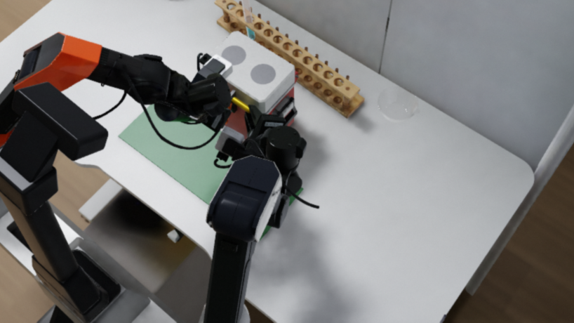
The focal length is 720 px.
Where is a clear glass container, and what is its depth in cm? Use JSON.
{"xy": [390, 98], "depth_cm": 160.5}
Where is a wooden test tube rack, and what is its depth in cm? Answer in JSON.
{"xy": [349, 101], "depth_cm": 160.4}
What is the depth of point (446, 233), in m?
1.439
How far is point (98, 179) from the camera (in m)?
2.388
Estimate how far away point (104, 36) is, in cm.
175.0
